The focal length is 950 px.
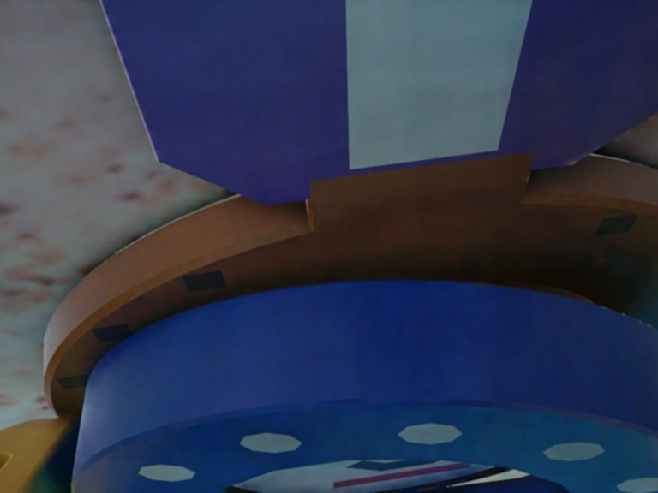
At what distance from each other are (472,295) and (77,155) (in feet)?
0.099

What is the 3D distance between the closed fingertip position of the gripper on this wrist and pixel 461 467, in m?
0.014

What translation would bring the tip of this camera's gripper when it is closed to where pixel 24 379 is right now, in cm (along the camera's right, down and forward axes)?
(-3.9, -0.8, 0.3)

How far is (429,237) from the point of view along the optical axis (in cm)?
7.3

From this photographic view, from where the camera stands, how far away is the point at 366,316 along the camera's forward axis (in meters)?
0.069

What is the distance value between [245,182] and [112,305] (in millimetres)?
21

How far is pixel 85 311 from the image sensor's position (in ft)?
0.260

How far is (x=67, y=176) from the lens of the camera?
69 mm

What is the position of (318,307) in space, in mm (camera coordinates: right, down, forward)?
(-1, 5, 70)

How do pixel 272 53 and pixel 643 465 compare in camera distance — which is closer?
pixel 272 53

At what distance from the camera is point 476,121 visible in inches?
2.35

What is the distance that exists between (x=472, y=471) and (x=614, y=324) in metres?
0.043

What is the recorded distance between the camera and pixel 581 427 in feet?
0.228

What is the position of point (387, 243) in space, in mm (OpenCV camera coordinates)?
(5, 0, 73)

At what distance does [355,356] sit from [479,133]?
0.061ft

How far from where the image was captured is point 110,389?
0.262 feet

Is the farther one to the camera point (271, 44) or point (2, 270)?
point (2, 270)

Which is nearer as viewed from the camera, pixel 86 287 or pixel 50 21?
pixel 50 21

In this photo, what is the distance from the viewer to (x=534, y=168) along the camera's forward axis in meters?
0.066

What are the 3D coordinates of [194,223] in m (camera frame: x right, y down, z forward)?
(-0.010, -0.002, 0.073)

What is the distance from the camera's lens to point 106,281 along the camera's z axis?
0.078 meters

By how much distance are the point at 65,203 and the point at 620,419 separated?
0.044m

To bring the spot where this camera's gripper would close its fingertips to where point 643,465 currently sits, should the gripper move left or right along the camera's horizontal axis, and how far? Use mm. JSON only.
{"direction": "right", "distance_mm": 20}

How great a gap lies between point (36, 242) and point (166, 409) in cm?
1.7
